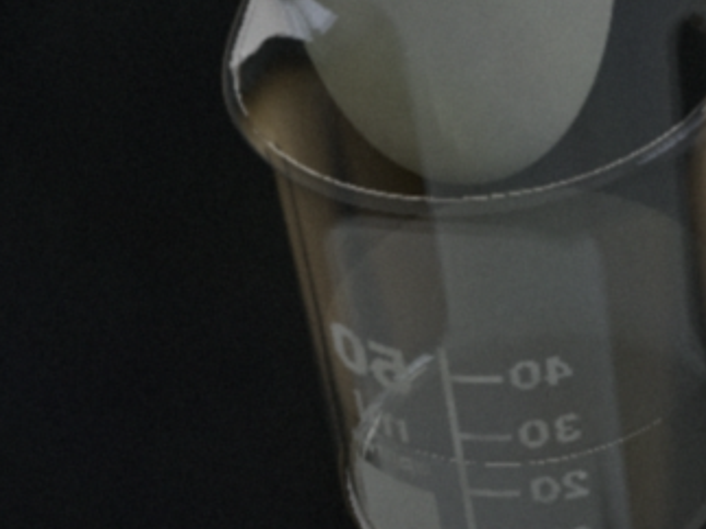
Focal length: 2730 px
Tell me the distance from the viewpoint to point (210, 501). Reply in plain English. The depth of point (210, 501) is 12.2 in.
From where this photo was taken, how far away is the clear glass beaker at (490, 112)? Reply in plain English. The clear glass beaker at (490, 112) has a depth from the camera of 11.8 in.
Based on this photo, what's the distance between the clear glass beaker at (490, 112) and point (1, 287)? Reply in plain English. A straight line from the clear glass beaker at (490, 112) to point (1, 287) would be 3.0 in long.
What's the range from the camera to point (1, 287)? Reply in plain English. The estimated depth of point (1, 287) from the camera is 13.5 in.
